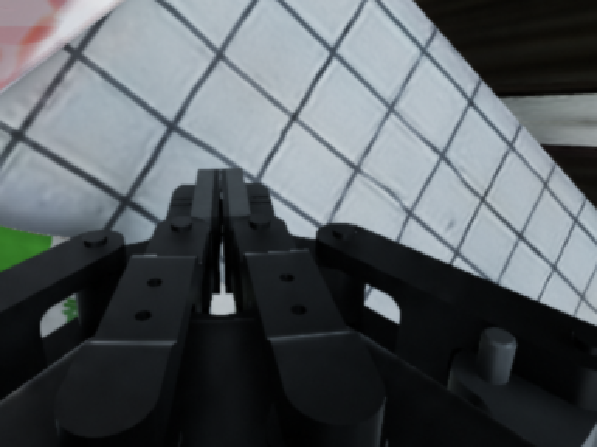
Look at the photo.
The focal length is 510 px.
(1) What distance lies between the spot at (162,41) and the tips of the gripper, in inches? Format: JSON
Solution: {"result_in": 3.5}
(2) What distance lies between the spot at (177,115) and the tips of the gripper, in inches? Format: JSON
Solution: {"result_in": 2.9}
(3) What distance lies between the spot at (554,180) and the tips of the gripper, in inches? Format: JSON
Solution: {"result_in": 11.4}
